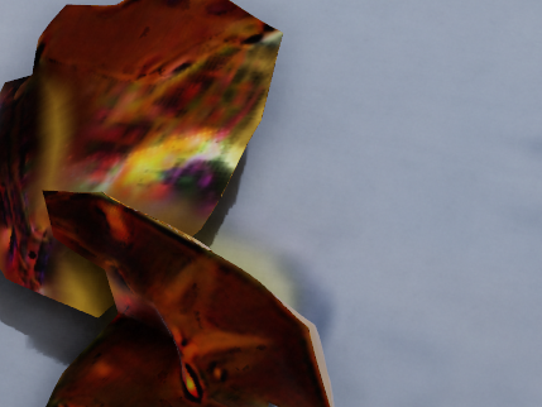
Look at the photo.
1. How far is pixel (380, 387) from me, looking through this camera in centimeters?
Estimated at 20.8 centimetres.
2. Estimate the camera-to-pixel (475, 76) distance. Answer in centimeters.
Close to 23.6 centimetres.
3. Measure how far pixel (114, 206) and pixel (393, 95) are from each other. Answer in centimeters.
approx 10.1 centimetres
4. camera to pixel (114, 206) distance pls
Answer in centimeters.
16.8 centimetres, roughly.
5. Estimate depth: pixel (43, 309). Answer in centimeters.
Approximately 20.7 centimetres.
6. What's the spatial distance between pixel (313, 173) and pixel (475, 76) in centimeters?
Around 5.6 centimetres.
